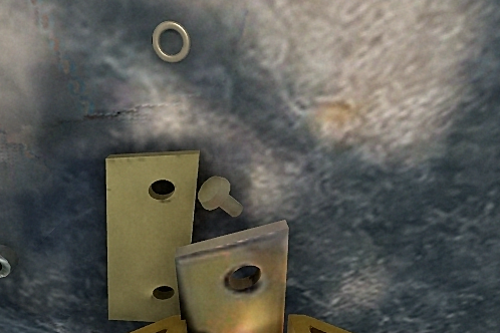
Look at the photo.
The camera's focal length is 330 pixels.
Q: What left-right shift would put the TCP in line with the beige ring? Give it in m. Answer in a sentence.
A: To line the gripper up with the beige ring, it needs to move 0.019 meters left.
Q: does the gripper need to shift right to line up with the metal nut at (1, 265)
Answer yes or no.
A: no
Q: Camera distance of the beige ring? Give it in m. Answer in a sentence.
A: The beige ring has a depth from the camera of 0.086 meters.
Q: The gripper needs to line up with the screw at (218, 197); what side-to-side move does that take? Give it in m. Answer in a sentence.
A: The sideways correction needed to align the end effector with the screw at (218, 197) is 0.006 meters left.
